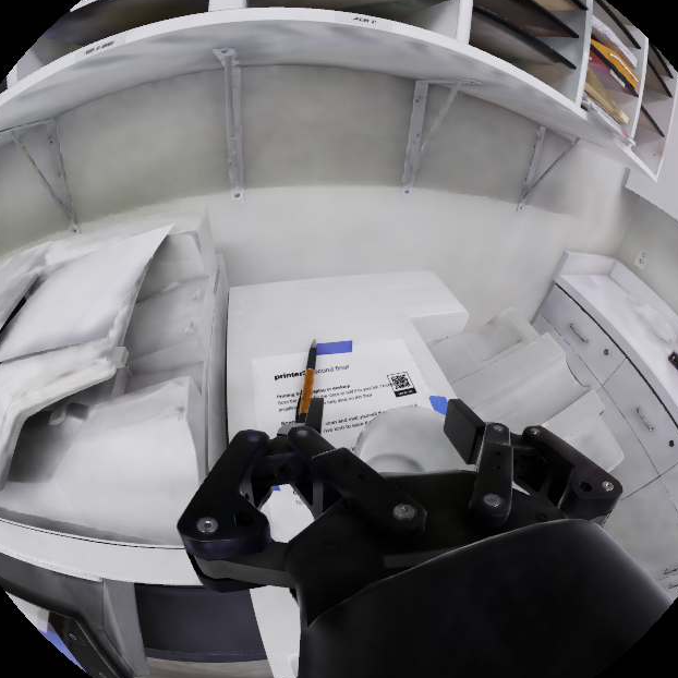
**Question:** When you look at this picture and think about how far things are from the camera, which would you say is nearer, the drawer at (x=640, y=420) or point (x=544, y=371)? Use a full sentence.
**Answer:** For the drawer at (x=640, y=420) versus point (x=544, y=371), closer to the camera is point (x=544, y=371).

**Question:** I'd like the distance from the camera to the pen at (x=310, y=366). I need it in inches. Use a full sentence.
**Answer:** The depth of the pen at (x=310, y=366) is 13.7 inches.

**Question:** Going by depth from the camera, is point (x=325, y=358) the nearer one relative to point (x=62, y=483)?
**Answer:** no

